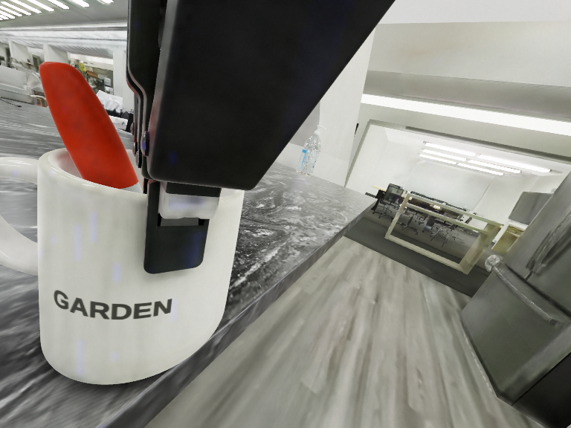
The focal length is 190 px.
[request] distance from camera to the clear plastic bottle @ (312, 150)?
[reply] 114.8 cm
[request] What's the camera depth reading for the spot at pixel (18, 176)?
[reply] 8.8 cm
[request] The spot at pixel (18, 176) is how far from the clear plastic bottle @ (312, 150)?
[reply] 115.6 cm
